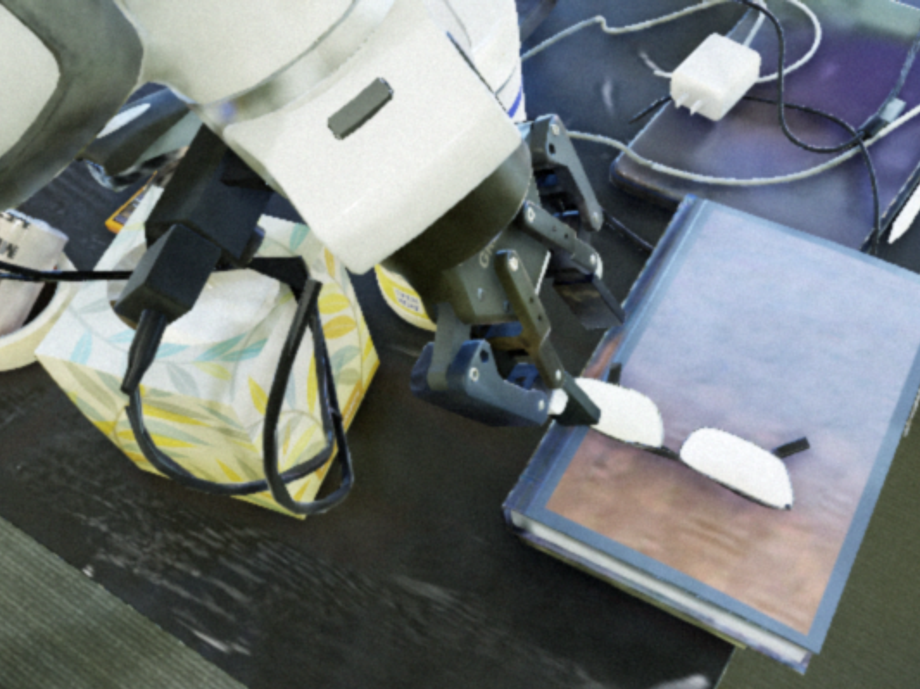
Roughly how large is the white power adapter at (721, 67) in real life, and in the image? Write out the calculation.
Actual size ≈ 5.8 cm
Endpoints: (686, 106), (743, 45)
Size in the image = √((743 − 686)² + (106 − 45)²) = 83 px
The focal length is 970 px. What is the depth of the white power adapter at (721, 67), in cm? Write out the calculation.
Distance = focal length × actual size / size in the image = 970 × 5.8 / 83 = 67.8 cm
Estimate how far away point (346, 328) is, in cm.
55.8
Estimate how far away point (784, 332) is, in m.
0.553
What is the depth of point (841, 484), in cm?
50.3
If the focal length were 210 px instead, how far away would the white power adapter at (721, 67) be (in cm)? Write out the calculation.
Distance = focal length × actual size / size in the image = 210 × 5.8 / 83 = 14.7 cm
